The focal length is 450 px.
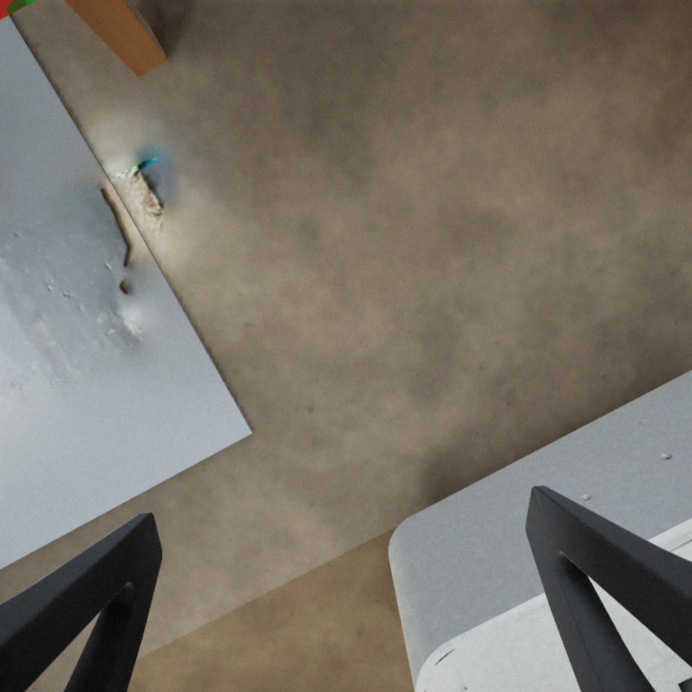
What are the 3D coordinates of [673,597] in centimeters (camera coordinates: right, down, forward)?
(4.6, 3.5, 6.4)

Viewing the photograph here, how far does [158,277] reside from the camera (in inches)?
21.49

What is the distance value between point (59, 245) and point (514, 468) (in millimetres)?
590

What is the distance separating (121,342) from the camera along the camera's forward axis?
0.556m

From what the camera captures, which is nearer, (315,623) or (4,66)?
(4,66)

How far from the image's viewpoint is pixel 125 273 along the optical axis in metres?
0.544

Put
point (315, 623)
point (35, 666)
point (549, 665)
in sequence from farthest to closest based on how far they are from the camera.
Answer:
1. point (315, 623)
2. point (549, 665)
3. point (35, 666)

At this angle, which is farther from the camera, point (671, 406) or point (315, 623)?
point (315, 623)

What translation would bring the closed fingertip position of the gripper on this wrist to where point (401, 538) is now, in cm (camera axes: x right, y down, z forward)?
(6.2, 17.3, 39.8)

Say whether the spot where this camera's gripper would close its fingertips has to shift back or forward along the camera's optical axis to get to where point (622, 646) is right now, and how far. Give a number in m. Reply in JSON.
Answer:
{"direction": "back", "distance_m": 0.023}

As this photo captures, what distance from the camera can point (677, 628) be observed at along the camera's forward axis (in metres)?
0.063

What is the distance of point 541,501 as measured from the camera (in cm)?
10.2

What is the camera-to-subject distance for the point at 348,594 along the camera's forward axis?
0.616 meters

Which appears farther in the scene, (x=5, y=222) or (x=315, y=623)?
(x=315, y=623)

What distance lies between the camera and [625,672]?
8.3 centimetres

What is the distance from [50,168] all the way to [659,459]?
706mm

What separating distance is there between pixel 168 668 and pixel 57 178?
65.1 cm

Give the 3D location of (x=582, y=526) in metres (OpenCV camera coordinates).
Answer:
(0.044, 0.034, 0.085)

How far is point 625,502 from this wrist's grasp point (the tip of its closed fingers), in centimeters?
37.5

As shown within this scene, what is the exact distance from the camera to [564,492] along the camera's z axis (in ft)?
1.426

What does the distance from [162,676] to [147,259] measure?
56.6cm

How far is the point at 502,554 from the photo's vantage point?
0.402 m

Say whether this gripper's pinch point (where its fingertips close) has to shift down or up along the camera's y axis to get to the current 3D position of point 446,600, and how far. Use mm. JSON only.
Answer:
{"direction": "down", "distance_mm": 174}

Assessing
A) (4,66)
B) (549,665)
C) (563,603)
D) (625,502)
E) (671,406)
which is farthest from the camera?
(4,66)

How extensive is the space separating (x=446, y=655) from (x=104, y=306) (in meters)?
0.508

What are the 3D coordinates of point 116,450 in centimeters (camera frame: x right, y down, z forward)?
(-29.0, 13.2, 57.5)

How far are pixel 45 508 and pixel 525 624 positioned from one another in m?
0.574
